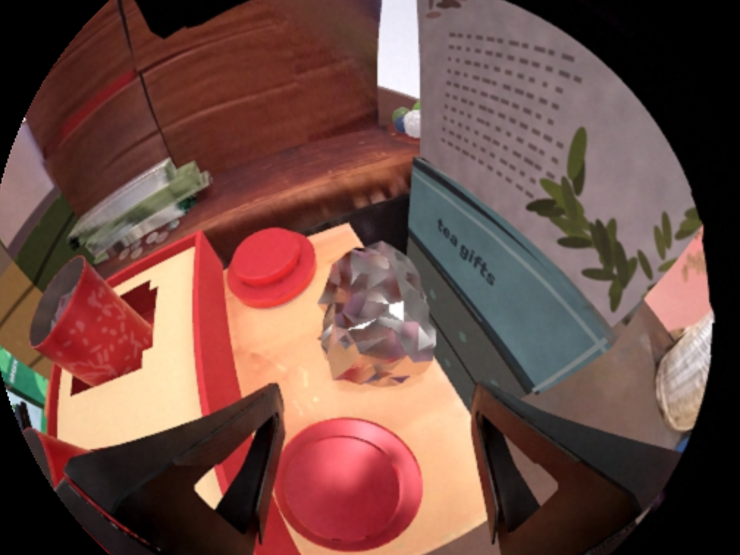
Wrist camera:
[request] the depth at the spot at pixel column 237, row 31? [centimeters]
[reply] about 23.9 cm
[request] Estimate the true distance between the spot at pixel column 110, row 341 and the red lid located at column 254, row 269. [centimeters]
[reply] about 15.1 cm
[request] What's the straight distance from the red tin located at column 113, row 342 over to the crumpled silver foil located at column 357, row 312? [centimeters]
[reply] about 21.0 cm
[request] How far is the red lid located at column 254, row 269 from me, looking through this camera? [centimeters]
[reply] about 22.0 cm
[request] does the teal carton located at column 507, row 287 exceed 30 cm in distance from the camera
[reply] no
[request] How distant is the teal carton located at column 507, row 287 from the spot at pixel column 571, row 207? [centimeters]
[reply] about 11.4 cm
